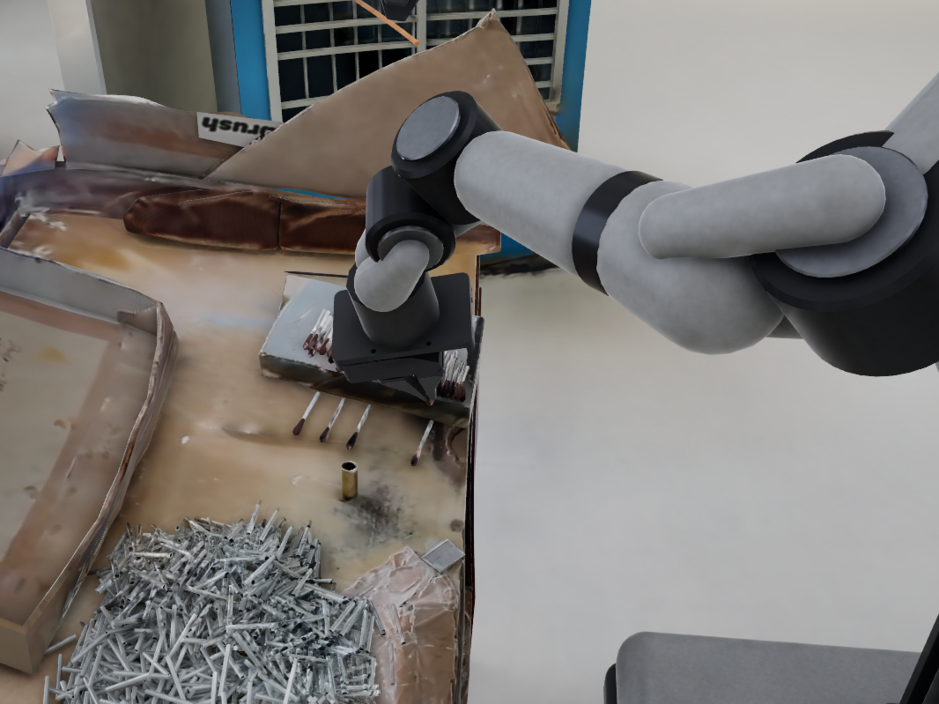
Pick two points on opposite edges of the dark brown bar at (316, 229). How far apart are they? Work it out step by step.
Physical span ≈ 5.6 cm
Edge pixels: (315, 252), (318, 197)
Span in pixels = √((318 - 315)² + (252 - 197)²) = 55 px
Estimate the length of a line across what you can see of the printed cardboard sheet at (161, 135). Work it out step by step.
Physical span ≈ 6.9 cm
Edge pixels: (158, 172), (164, 105)
Span in pixels = √((164 - 158)² + (172 - 105)²) = 67 px
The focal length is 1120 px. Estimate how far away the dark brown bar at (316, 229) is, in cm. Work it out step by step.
Distance from the camera = focal length × physical span / span in pixels = 1120 × 5.6 / 55 = 114.0 cm
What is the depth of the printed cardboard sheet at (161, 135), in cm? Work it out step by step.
Distance from the camera = focal length × physical span / span in pixels = 1120 × 6.9 / 67 = 115.3 cm
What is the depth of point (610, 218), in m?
0.538
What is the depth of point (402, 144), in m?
0.675
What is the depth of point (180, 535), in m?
0.830
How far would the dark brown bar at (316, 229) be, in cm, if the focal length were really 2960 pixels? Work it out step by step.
Distance from the camera = focal length × physical span / span in pixels = 2960 × 5.6 / 55 = 301.4 cm
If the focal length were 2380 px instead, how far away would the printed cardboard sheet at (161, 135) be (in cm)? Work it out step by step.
Distance from the camera = focal length × physical span / span in pixels = 2380 × 6.9 / 67 = 245.1 cm
